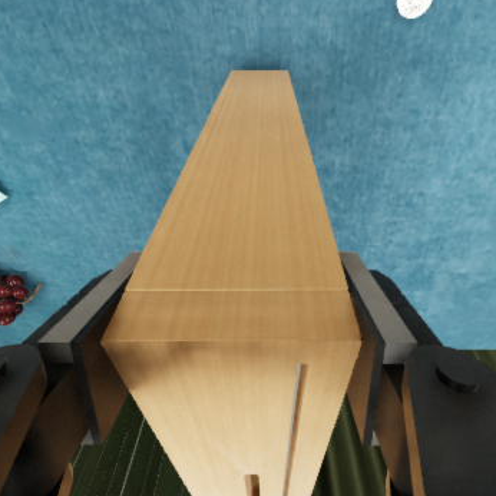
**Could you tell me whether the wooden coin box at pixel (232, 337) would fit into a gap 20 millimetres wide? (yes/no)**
No

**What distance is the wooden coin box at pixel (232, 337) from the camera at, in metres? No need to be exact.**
0.05 metres

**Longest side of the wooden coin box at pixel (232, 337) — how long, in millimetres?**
133 millimetres

